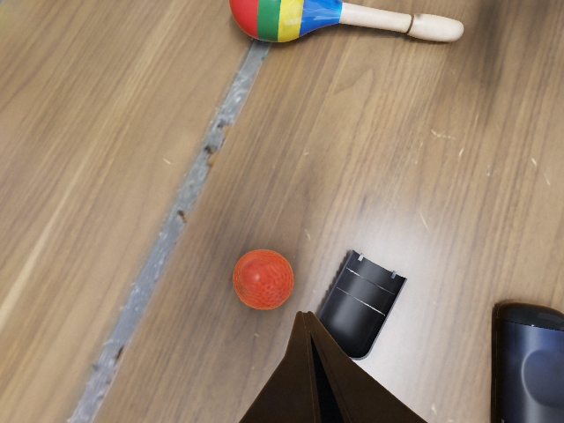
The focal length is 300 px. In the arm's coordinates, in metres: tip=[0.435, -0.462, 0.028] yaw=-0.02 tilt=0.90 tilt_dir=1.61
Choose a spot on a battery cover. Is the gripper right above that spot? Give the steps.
Battery cover: pixel (355, 300)
Where the gripper would land: (304, 296)
Gap right in the image ≈ 0.037 m
Gap up in the image ≈ -0.003 m
Image right, in the arm's axes = (cos(yaw), sin(yaw)) = (cos(-0.02), sin(-0.02)) = (1.000, -0.020)
Image up, in the arm's axes = (-sin(yaw), cos(yaw)) = (0.020, 1.000)
Move = gap right · image right + gap up · image up = 0.037 · (1.000, -0.020) + (-0.003) · (0.020, 1.000) = (0.037, -0.004) m
Goal = tip + move = (0.435, -0.462) + (0.037, -0.004) = (0.472, -0.466) m
Distance to move = √(0.037² + (-0.004)²) = 0.037 m
Lined up (within 0.02 m)? 0.037 ≥ 0.02, so no
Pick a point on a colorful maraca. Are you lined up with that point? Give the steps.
Colorful maraca: pixel (266, 27)
Where the gripper would land: (304, 296)
Gap right in the image ≈ -0.026 m
Gap up in the image ≈ 0.205 m
Image right, in the arm's axes = (cos(yaw), sin(yaw)) = (cos(-0.02), sin(-0.02)) = (1.000, -0.020)
Image up, in the arm's axes = (-sin(yaw), cos(yaw)) = (0.020, 1.000)
Move = gap right · image right + gap up · image up = -0.026 · (1.000, -0.020) + 0.205 · (0.020, 1.000) = (-0.022, 0.206) m
Goal = tip + move = (0.435, -0.462) + (-0.022, 0.206) = (0.413, -0.256) m
Distance to move = √((-0.022)² + 0.206²) = 0.207 m
Lined up (within 0.02 m)? 0.207 ≥ 0.02, so no
